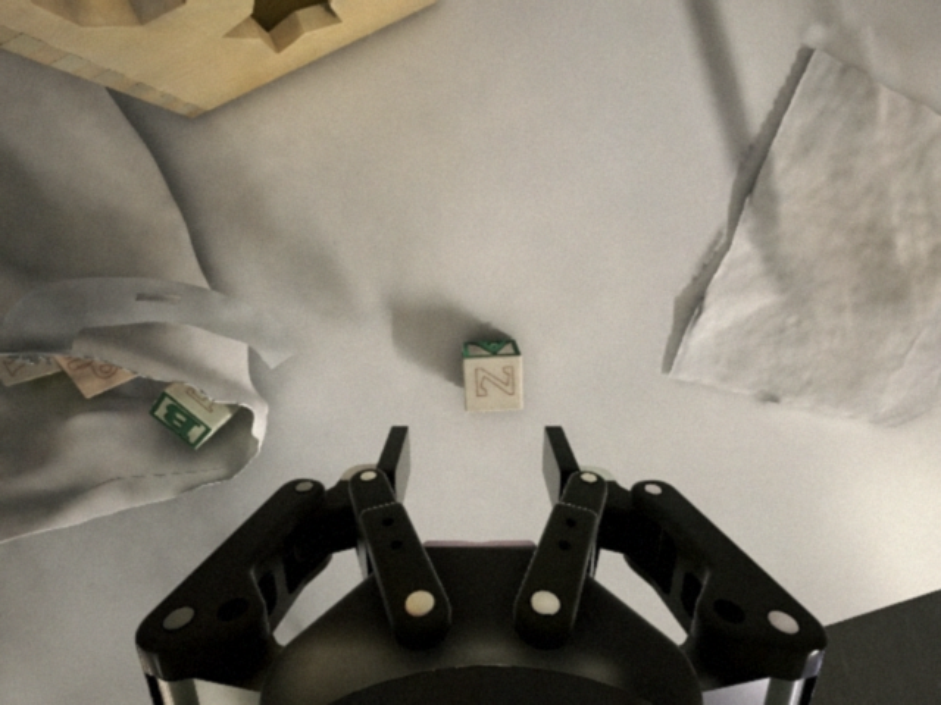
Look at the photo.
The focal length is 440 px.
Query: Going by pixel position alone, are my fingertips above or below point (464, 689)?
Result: In the 2D image, the fingertips are above point (464, 689).
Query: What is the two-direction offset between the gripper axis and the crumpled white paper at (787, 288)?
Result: Go 6.7 inches to the right and 2.2 inches up.
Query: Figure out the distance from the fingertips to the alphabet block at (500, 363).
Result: Looks like 1.8 inches.
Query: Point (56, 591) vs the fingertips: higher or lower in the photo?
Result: Point (56, 591) is lower in the photo.
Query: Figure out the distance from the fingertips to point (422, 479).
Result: Looks like 3.9 inches.
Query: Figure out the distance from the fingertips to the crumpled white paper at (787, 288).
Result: Looks like 7.6 inches.
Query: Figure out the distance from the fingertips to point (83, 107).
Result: Looks like 8.6 inches.
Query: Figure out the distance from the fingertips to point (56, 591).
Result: Looks like 12.8 inches.
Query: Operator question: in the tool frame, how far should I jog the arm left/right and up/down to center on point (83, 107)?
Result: In the gripper's own frame, pointing the fingers straight at point (83, 107) calls for a shift of 6.6 inches to the left and 5.4 inches up.
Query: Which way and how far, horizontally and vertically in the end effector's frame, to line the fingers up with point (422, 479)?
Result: In the tool frame, pointing the fingers straight at point (422, 479) calls for a shift of 1.3 inches to the left and 2.5 inches down.
